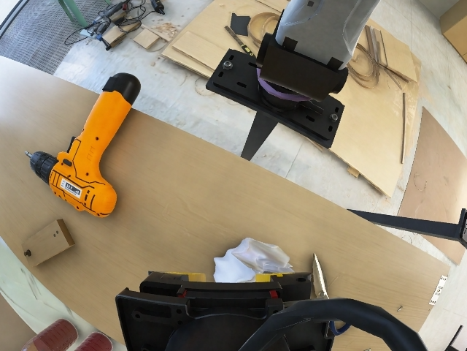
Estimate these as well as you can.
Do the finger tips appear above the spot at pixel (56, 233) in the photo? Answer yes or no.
no
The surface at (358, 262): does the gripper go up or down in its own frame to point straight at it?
down
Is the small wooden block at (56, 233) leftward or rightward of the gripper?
left
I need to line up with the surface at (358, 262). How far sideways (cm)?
20.6 to the right
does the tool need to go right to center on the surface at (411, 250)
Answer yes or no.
yes
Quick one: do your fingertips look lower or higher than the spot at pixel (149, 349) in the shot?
higher
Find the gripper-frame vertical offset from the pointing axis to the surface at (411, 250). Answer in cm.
4.1 down
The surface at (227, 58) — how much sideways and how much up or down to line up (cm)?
0.7 to the left, 27.9 up
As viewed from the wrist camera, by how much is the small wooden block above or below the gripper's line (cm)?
0.3 up
